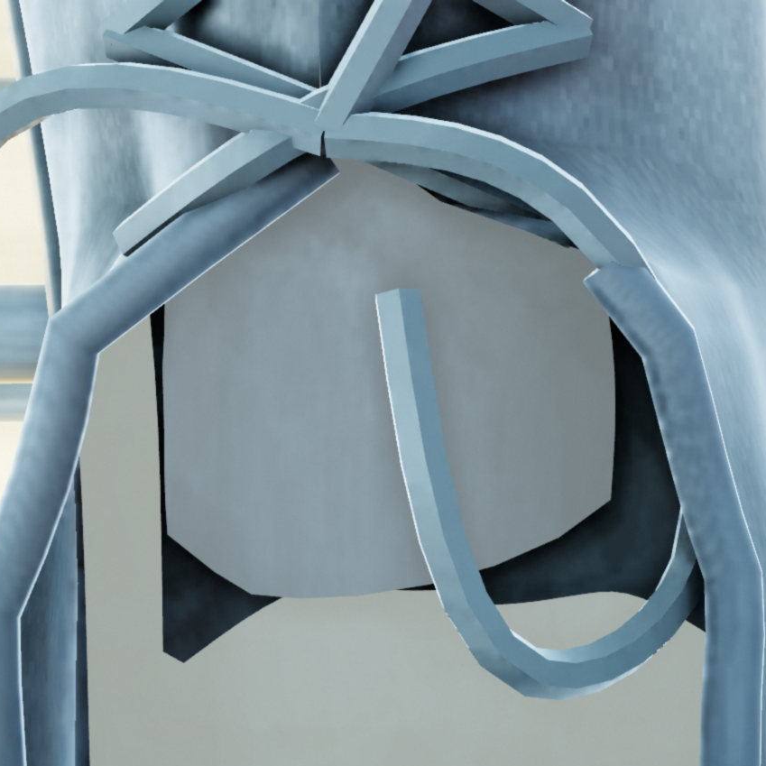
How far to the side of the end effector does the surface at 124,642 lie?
Left: 1.2 inches

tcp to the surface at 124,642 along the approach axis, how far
0.4 inches

